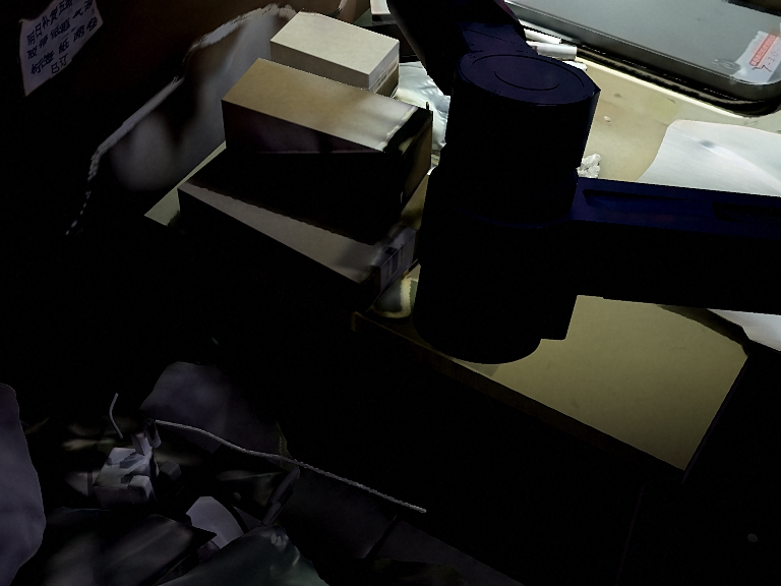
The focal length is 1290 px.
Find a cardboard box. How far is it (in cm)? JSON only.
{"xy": [287, 128], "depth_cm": 127.9}
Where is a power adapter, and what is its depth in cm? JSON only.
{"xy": [135, 491], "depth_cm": 110.6}
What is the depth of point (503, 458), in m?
1.290
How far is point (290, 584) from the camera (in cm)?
111.4
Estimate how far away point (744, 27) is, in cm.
153.0
